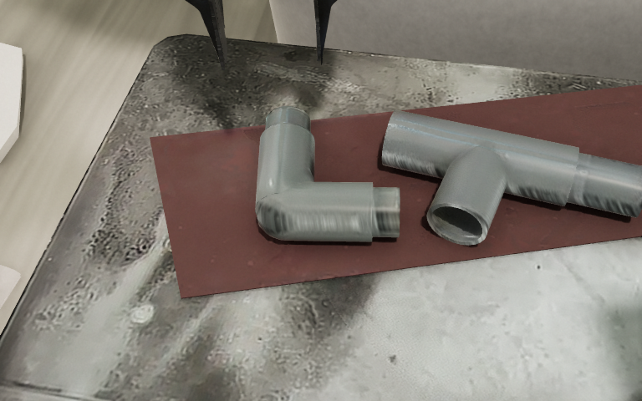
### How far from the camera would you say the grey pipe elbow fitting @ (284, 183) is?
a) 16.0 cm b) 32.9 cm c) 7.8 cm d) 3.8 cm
b

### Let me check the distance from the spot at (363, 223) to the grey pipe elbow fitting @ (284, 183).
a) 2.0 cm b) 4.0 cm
b

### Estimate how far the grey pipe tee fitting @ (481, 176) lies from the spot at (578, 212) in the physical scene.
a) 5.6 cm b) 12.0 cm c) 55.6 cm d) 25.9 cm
a

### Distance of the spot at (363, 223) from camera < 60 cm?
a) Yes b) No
a

